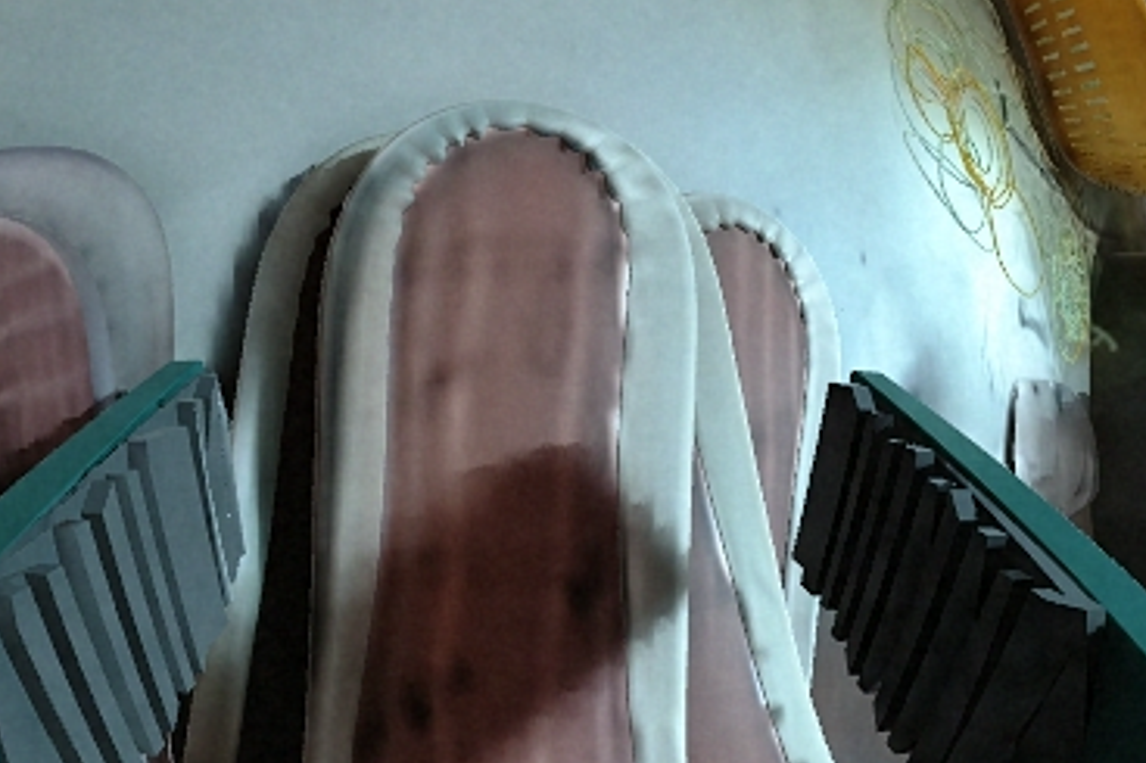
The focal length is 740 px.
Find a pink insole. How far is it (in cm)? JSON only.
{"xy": [543, 599], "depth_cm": 9.5}
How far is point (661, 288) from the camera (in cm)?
10.1
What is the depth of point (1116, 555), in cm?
29.4
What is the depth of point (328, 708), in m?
0.093
